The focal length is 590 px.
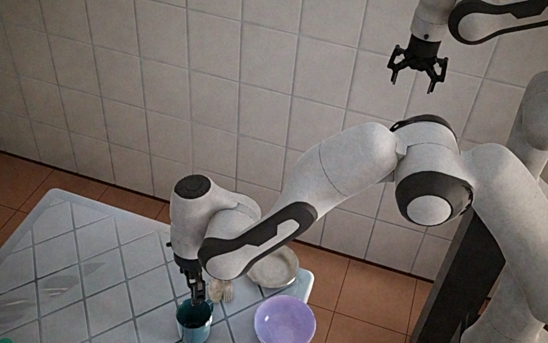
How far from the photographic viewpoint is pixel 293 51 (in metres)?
2.022

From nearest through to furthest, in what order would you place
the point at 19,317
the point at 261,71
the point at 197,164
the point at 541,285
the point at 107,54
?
the point at 541,285 → the point at 19,317 → the point at 261,71 → the point at 107,54 → the point at 197,164

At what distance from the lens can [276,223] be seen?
101.7 centimetres

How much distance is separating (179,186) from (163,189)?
1.640m

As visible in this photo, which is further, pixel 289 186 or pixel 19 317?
pixel 19 317

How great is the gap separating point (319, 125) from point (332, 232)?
1.876ft

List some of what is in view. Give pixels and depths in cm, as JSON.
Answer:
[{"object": "light purple bowl", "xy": [286, 325], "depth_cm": 146.9}]

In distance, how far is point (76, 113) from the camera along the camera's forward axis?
8.476 feet

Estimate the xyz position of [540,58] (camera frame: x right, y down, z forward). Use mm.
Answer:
(796, -338, 1760)

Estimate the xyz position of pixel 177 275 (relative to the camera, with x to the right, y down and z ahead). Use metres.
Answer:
(-0.254, 0.272, 1.551)

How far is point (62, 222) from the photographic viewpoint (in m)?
1.639

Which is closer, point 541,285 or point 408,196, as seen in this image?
point 408,196

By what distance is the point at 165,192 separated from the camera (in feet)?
8.993

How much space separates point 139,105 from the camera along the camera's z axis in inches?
95.67

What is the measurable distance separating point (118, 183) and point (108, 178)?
0.160ft

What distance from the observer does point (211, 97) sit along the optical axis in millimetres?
2275

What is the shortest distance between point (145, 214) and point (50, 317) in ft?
4.259

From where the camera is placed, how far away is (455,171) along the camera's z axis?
935mm
